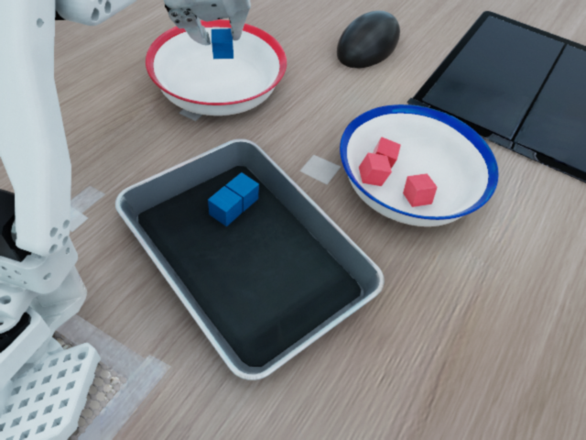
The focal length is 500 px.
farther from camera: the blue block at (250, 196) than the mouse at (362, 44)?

No

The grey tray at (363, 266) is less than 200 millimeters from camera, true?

No

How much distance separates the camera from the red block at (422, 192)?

About 437 millimeters

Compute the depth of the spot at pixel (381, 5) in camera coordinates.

About 671 millimeters

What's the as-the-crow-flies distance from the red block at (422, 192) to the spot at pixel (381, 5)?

About 352 millimeters

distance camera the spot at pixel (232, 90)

About 533 millimeters

